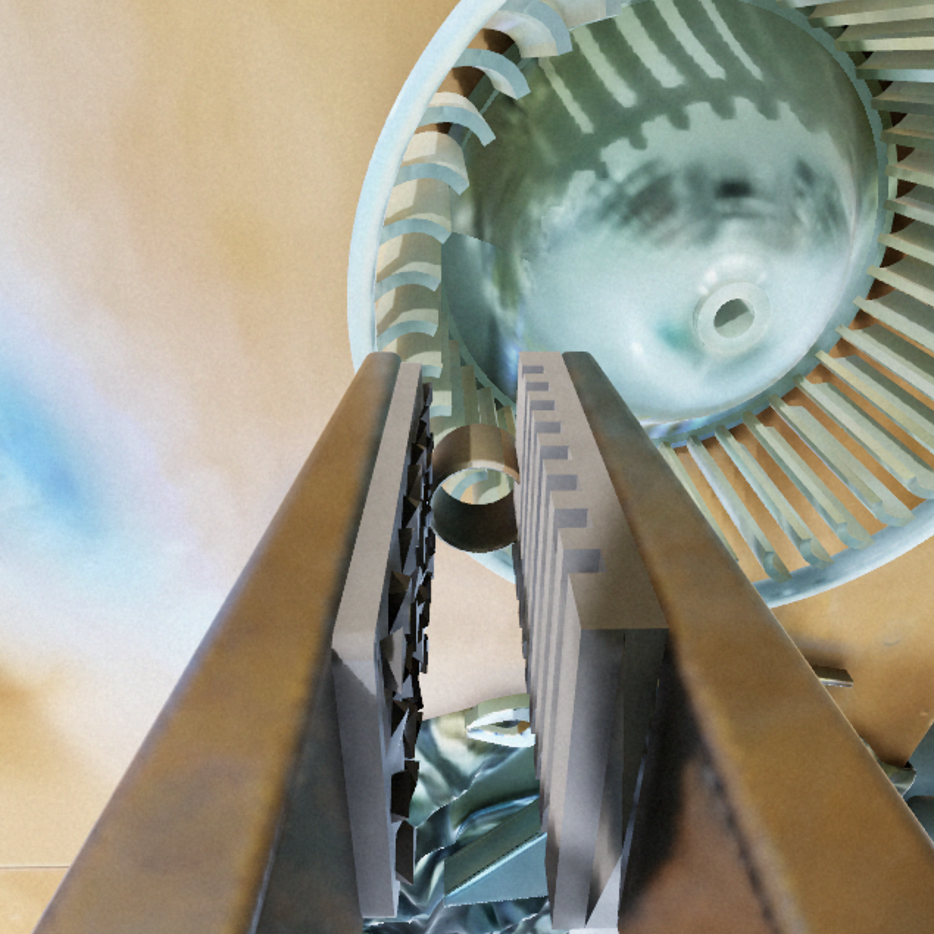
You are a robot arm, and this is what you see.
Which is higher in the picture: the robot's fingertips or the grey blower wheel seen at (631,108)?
The grey blower wheel seen at (631,108)
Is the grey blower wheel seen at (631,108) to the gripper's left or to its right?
Right
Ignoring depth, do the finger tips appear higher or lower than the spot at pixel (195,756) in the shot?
Higher
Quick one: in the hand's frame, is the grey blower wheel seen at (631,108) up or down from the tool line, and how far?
Up by 3.3 centimetres
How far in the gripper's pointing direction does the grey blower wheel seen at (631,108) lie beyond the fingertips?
9.6 centimetres
